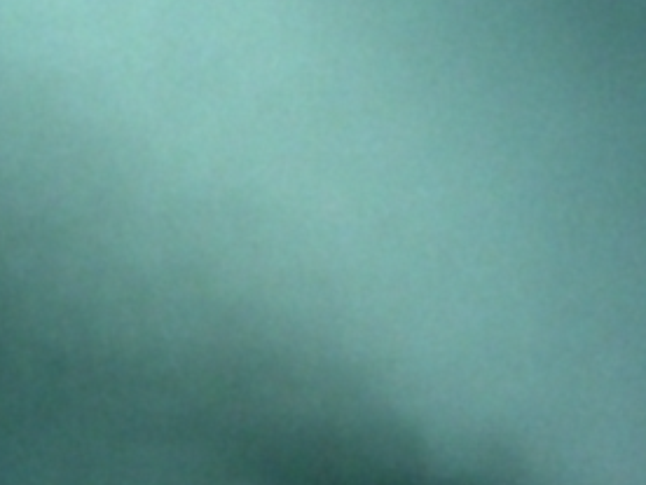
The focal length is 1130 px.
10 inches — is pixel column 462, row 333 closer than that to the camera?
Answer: Yes.
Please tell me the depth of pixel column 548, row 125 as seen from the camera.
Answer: Roughly 8 inches from the viewpoint.
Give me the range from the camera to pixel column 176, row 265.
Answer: It's roughly 7 inches from the lens.
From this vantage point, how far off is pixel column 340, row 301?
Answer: I'd say 7 inches.
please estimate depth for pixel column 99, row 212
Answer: Roughly 7 inches.
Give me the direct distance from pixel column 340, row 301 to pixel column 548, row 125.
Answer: My estimate is 2 inches.
